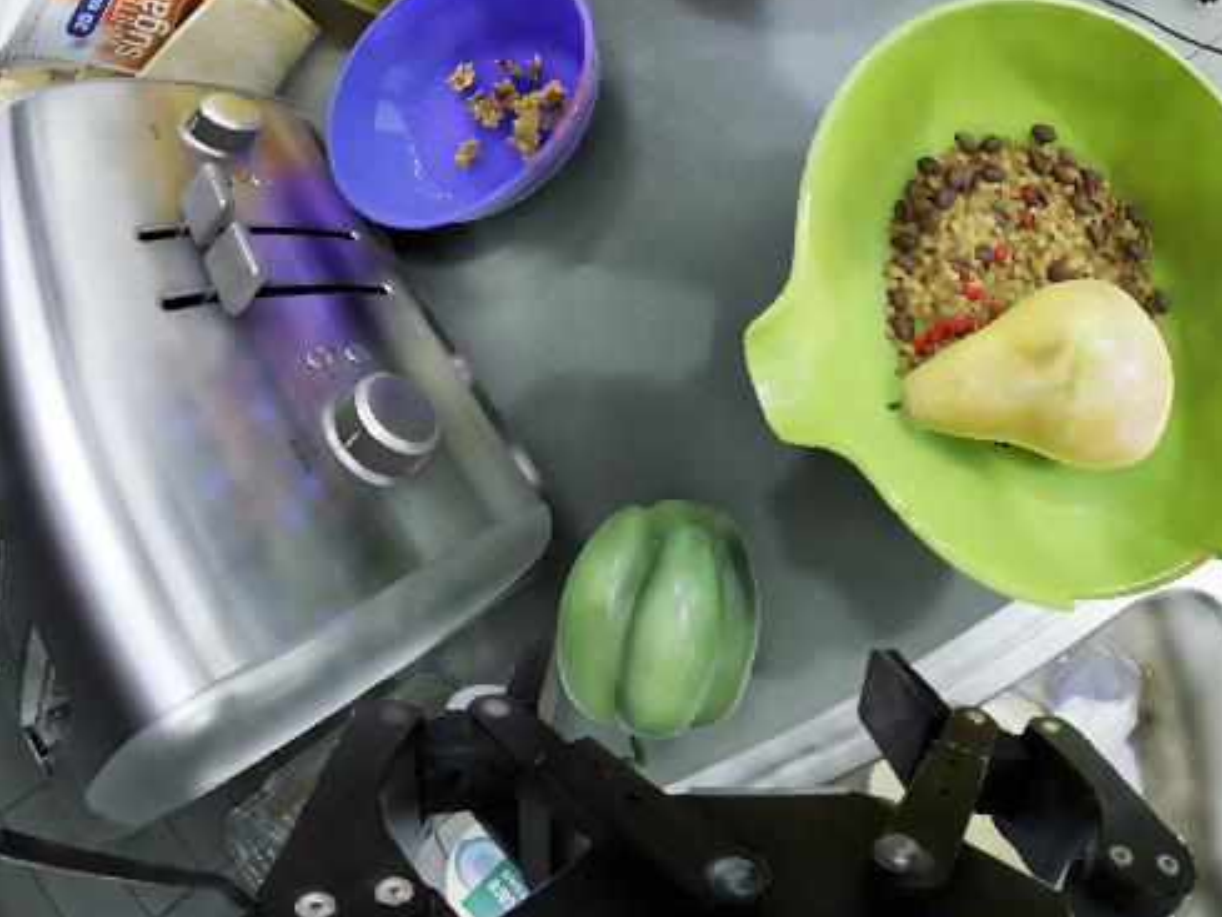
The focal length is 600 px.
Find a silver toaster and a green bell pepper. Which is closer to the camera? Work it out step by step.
Silver toaster: pixel (101, 470), depth ≈ 12.0 cm
Green bell pepper: pixel (668, 585), depth ≈ 19.4 cm
Comparison: 12.0 < 19.4
Closer to the camera: silver toaster
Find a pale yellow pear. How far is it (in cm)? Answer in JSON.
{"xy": [1075, 338], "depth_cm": 13.5}
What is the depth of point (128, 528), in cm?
12.1
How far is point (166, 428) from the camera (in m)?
0.134
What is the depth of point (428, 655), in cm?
33.9
